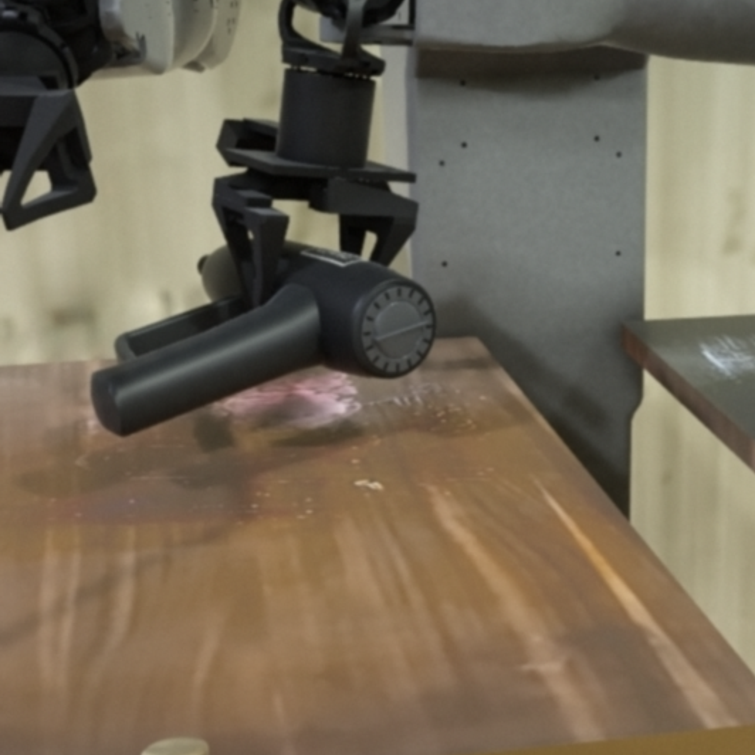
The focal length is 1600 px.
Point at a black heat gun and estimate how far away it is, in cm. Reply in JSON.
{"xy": [352, 335], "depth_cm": 92.9}
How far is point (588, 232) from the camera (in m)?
1.23
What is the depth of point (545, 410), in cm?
126.8
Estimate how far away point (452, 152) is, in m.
1.19
